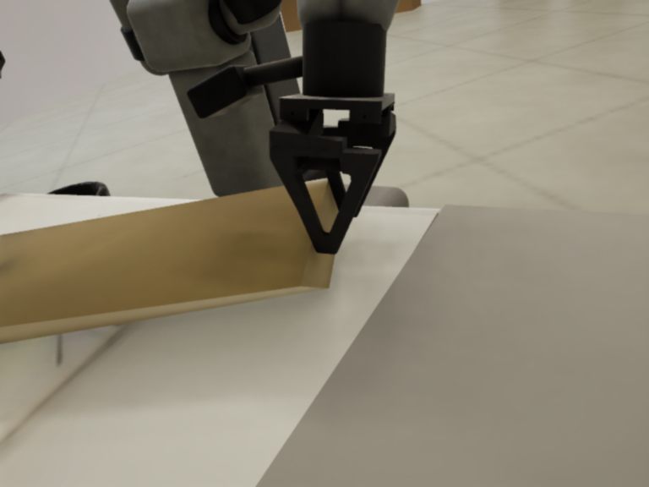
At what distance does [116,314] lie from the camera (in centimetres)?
34.4

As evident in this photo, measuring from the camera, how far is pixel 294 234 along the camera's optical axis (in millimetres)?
357

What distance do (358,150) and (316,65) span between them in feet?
0.22

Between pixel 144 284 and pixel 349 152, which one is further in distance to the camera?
pixel 144 284

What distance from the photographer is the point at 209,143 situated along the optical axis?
39.56 inches

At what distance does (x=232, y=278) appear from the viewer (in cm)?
32.7

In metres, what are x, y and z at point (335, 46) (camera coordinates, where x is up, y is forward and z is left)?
(0.123, 0.317, -0.007)

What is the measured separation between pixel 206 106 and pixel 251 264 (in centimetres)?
11.7

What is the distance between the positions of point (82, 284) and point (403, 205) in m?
0.88

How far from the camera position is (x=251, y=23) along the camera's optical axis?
32.30 inches

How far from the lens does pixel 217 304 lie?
365 mm

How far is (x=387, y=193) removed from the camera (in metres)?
1.15

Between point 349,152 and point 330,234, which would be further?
point 330,234

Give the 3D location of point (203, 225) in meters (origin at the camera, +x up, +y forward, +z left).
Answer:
(0.015, 0.404, 0.097)

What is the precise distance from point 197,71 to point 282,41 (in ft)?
0.70

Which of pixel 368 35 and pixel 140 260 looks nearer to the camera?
pixel 368 35

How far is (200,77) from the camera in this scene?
91.9cm

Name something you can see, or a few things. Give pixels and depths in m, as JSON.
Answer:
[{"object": "brown carton", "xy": [239, 265], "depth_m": 0.338}]
